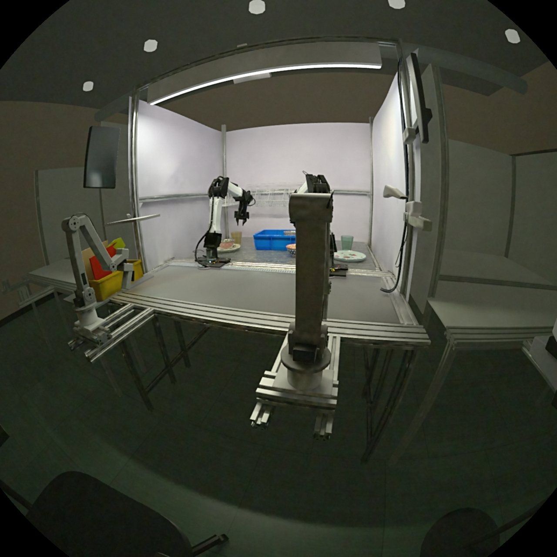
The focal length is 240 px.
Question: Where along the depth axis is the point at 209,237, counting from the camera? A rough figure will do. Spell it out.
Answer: one hundred twenty-two centimetres

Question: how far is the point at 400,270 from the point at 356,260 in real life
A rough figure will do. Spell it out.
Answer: forty centimetres

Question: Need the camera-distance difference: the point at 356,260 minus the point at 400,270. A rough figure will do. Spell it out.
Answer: thirty-nine centimetres

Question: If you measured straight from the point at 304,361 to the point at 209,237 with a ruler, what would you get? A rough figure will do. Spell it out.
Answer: one hundred two centimetres

